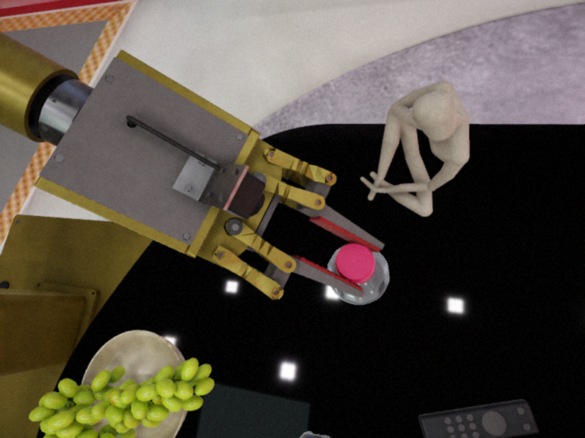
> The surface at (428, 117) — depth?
Its depth is about 0.305 meters.
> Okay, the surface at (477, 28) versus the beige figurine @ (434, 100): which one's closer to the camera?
The nearer one is the beige figurine @ (434, 100).
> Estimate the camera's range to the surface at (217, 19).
It's roughly 1.248 meters from the lens.
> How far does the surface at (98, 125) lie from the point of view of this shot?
That's 0.173 meters.
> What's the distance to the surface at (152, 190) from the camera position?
About 0.180 meters from the camera.
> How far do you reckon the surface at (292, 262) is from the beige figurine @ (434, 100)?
Straight line: 0.222 meters.
